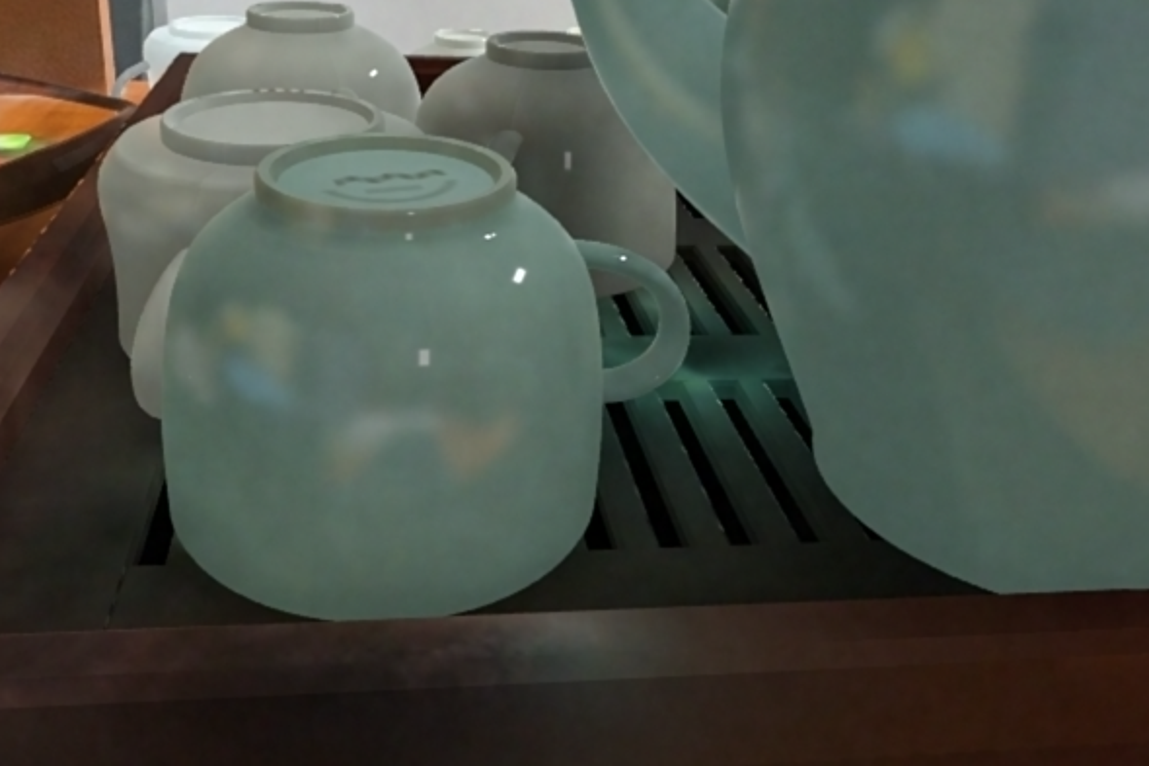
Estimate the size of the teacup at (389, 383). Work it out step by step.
Real size: about 6.4 cm
Edge pixels: (263, 604), (514, 167)
Apparent size = sqrt((514 - 263)^2 + (604 - 167)^2) = 504 px
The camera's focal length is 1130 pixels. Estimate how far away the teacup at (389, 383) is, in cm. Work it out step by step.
Distance = focal length * real size / apparent size = 1130 * 6.4 / 504 = 14.3 cm
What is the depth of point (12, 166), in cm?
33.8
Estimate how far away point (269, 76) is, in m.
0.253
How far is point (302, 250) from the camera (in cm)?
13.7
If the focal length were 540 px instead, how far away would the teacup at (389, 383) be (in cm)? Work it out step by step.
Distance = focal length * real size / apparent size = 540 * 6.4 / 504 = 6.9 cm
